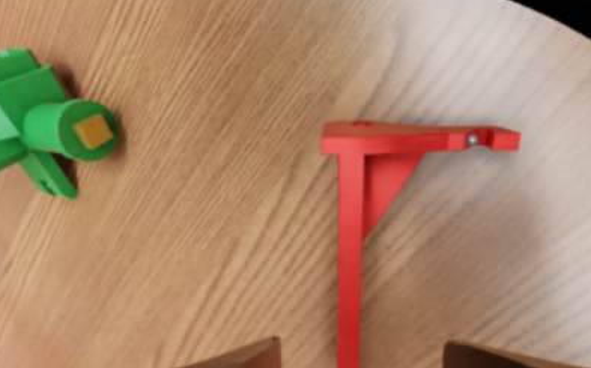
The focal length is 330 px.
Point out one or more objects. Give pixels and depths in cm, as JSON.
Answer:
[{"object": "red bracket", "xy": [369, 152], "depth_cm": 12.3}]

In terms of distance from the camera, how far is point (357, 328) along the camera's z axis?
150mm

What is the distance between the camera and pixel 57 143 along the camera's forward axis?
208mm

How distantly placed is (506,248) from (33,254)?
0.353 m

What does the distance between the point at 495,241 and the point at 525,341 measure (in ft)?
0.160

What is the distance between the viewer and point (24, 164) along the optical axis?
0.252m

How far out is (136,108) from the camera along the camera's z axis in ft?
0.761

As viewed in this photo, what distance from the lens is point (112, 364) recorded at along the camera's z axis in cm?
27.8

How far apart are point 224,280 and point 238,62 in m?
0.134

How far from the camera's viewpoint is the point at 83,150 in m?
0.220

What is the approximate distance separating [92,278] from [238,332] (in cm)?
13.3

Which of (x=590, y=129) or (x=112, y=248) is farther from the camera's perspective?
(x=112, y=248)

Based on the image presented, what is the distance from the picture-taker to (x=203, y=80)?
0.673 ft

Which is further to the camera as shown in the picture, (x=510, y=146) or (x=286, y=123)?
(x=286, y=123)

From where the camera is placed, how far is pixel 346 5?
161mm

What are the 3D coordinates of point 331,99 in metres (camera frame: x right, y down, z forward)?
(0.020, -0.044, 0.171)

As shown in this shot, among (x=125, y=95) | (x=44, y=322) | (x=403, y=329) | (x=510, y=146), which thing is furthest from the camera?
(x=44, y=322)

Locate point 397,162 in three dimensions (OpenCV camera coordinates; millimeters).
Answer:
(44, -9, 138)
